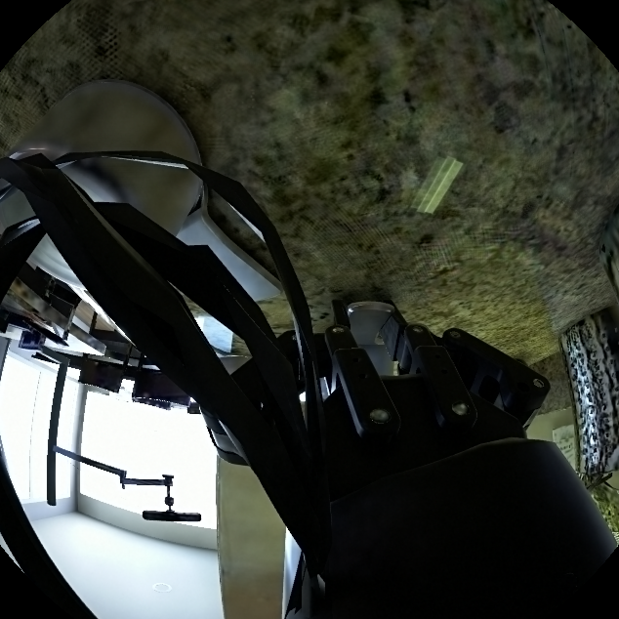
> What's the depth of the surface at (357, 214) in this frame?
9.9 cm
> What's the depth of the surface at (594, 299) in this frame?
15.4 cm
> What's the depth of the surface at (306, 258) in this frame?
12.5 cm
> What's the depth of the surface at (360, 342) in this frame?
18.6 cm
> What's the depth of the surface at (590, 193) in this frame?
6.7 cm
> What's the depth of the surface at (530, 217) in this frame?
8.9 cm
